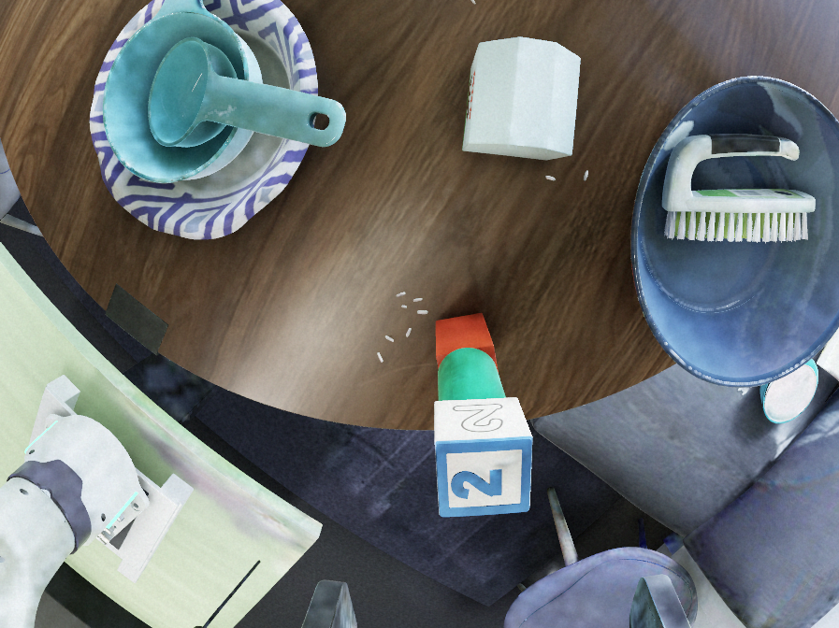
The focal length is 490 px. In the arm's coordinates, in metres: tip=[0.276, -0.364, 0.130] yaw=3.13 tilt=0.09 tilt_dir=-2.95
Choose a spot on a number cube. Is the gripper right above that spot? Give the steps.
Number cube: pixel (501, 468)
Where the gripper would land: (479, 492)
Error right in the picture ≈ 0.008 m
Error up in the picture ≈ 0.010 m
Picture right, in the arm's axes = (cos(yaw), sin(yaw)) = (cos(3.13), sin(3.13)) = (-1.000, 0.012)
Picture up, in the arm's axes = (-sin(yaw), cos(yaw)) = (-0.012, -1.000)
Move = error right · picture right + error up · picture up = 0.008 · (-1.000, 0.012) + 0.010 · (-0.012, -1.000) = (-0.008, -0.010) m
Goal = tip + move = (0.276, -0.364) + (-0.008, -0.010) = (0.268, -0.374) m
Distance to move = √((-0.008)² + (-0.010)²) = 0.013 m
Lined up (within 0.02 m)? 0.013 < 0.02, so yes
